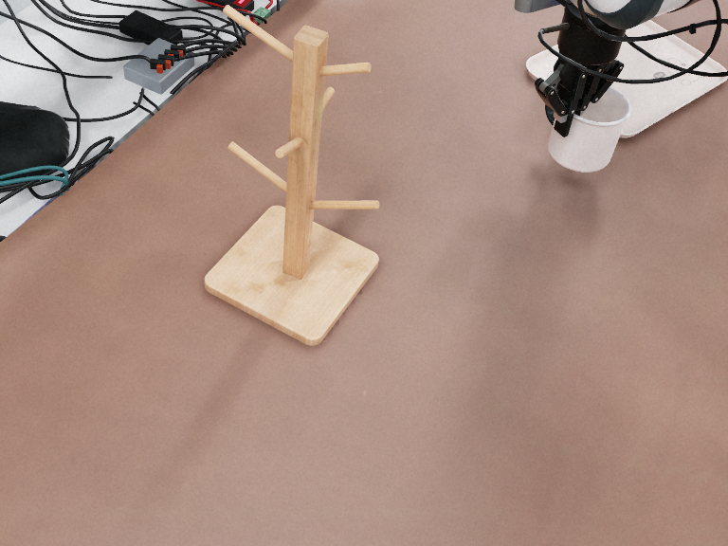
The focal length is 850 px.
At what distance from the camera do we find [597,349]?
102.2 centimetres

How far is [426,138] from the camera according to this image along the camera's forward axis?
4.053ft

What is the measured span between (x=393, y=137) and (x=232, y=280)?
0.361 m

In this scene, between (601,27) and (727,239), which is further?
(727,239)

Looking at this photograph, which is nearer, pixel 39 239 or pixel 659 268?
pixel 39 239

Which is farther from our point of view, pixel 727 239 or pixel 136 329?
pixel 727 239

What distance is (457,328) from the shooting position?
3.337 ft

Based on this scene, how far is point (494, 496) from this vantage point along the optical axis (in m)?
0.881

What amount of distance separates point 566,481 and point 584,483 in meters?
0.020

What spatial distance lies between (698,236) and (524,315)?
0.311 meters

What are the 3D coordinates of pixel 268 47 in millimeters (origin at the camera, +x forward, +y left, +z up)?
(1332, 150, 354)

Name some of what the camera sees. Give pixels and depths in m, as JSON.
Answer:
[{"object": "wooden cup rack", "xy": [265, 282], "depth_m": 1.011}]

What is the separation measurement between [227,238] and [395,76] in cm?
43.0

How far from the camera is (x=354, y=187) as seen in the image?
115.3 cm

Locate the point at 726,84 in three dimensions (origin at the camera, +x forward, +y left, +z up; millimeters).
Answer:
(1416, -606, 315)

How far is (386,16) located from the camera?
4.682 ft

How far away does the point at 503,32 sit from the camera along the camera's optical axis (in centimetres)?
143.8

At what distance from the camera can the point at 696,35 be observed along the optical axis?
4.936ft
